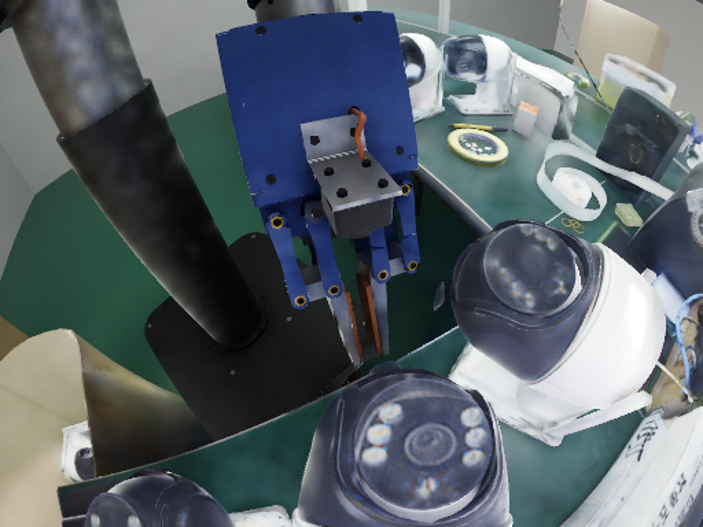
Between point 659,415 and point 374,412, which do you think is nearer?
point 374,412

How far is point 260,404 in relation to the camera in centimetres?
62.6

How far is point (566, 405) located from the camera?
0.623 feet

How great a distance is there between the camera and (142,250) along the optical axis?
414 millimetres

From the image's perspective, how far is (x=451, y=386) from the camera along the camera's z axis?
13.3 cm

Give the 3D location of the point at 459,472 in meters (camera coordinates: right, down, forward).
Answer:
(0.046, 0.089, 0.105)

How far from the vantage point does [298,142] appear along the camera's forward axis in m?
0.124

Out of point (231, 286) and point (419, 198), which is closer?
point (231, 286)

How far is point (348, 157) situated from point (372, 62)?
47mm

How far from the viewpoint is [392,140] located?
13.6 cm

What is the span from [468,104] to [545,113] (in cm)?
18.0

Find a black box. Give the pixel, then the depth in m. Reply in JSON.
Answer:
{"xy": [628, 143], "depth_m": 0.395}

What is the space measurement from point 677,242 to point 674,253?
0.018 m

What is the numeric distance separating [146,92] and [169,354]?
25.74 inches

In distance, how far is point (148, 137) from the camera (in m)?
0.318

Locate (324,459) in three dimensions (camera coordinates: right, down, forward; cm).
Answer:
(-1.2, 8.5, 11.6)

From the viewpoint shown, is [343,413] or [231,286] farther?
[231,286]

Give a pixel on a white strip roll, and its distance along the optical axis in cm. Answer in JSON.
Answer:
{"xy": [574, 185], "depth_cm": 42.7}

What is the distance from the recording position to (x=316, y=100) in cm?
11.9

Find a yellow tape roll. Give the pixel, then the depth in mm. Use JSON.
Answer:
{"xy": [483, 161], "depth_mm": 478}
